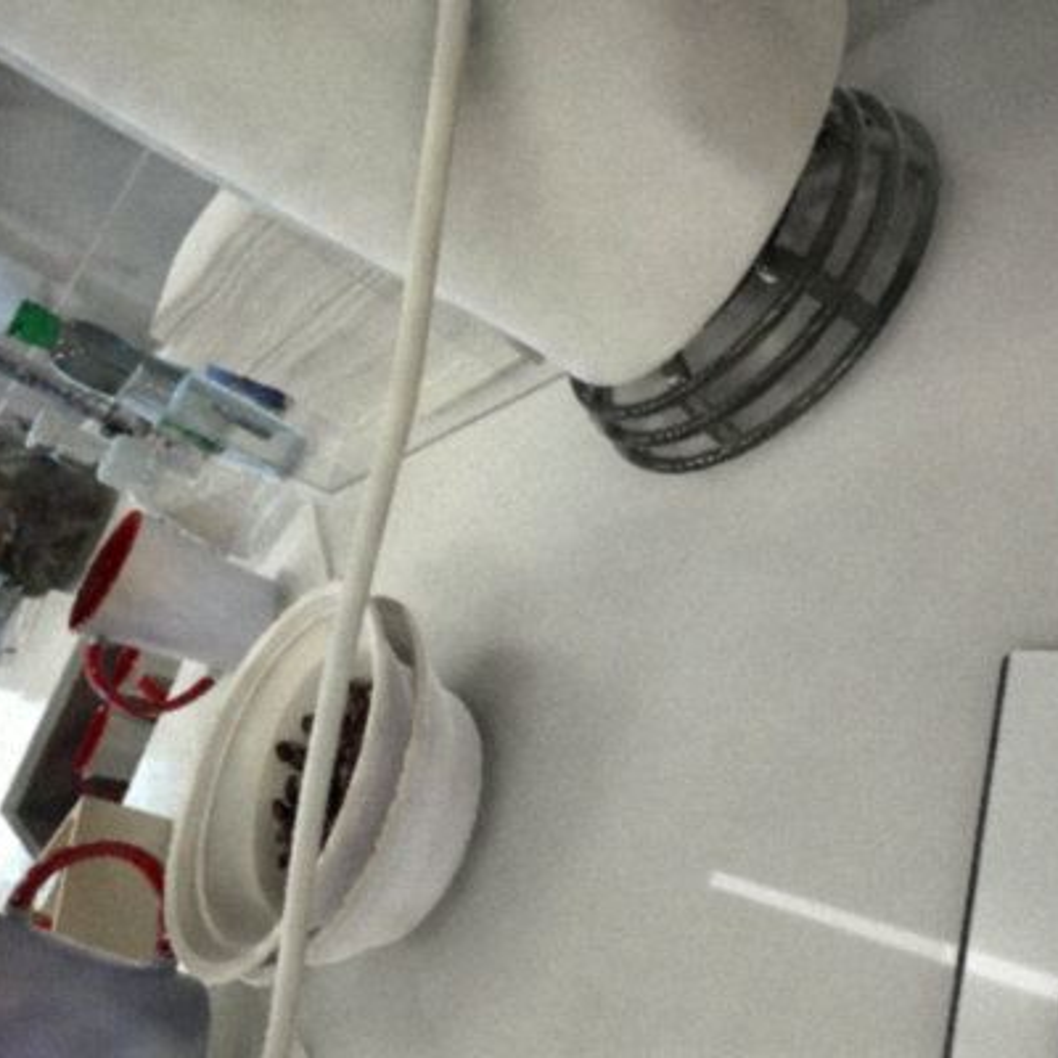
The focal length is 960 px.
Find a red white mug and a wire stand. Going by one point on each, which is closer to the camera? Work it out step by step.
Red white mug: at (226, 599), depth: about 63.9 cm
Wire stand: at (858, 308), depth: about 30.8 cm
Compare the depths: 30.8 < 63.9
Closer: wire stand
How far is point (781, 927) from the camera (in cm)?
24.9
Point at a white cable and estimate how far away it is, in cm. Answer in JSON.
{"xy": [329, 726], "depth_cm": 26.7}
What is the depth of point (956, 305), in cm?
29.2
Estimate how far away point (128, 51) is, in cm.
25.4
